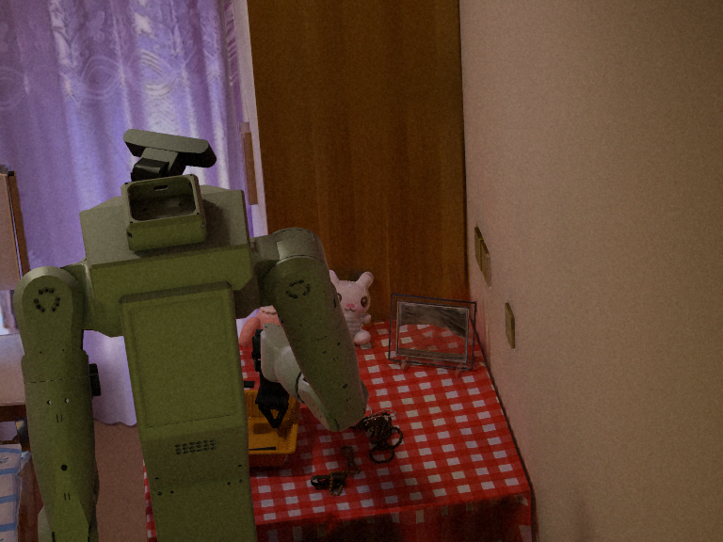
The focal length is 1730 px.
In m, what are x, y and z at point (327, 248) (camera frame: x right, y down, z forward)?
(-0.084, -0.054, 4.217)

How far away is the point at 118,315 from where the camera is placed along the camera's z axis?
298.6 centimetres

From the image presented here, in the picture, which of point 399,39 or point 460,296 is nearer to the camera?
point 399,39

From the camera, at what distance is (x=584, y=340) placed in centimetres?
299.9

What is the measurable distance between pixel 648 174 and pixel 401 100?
1678 millimetres

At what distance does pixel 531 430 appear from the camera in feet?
11.984

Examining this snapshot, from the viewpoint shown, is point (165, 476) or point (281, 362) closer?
point (165, 476)

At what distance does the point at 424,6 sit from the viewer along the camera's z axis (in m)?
3.951

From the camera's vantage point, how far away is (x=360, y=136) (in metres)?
4.086

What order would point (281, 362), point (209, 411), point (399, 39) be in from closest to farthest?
point (209, 411)
point (281, 362)
point (399, 39)

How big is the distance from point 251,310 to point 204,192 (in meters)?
0.252

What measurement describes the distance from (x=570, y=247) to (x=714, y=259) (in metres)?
0.872

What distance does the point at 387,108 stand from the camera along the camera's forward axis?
4060 millimetres

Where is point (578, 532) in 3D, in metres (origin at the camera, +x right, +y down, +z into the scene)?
(0.408, 0.491, 3.256)

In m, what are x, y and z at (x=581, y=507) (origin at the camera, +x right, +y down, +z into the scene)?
(0.406, 0.437, 3.200)

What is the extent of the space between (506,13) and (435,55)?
646mm

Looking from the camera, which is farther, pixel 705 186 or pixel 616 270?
pixel 616 270

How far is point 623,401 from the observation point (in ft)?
9.010

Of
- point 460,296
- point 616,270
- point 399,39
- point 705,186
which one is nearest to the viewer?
point 705,186

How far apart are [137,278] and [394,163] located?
1447 millimetres

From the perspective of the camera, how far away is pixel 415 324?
411.5cm

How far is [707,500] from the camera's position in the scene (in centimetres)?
231.3

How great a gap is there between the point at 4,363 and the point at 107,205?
6.704ft
